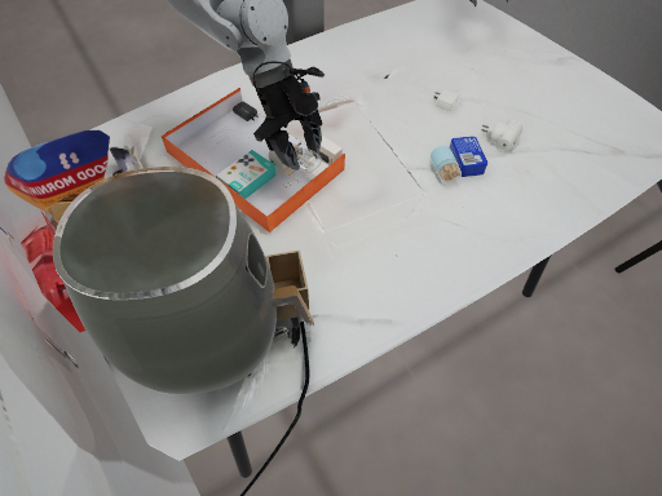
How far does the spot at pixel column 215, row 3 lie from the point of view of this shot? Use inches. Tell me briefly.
Close to 29.7 inches.
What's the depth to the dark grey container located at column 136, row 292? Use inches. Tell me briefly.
The depth is 19.9 inches.
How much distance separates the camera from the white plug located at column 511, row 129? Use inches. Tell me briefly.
40.1 inches, roughly.
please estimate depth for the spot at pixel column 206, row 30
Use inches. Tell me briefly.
Close to 29.5 inches.
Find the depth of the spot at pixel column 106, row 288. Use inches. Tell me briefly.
Around 20.1 inches.
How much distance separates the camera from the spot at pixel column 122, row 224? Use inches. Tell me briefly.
About 22.0 inches from the camera.
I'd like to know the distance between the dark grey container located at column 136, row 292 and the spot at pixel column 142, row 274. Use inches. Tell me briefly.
About 1.0 inches apart.
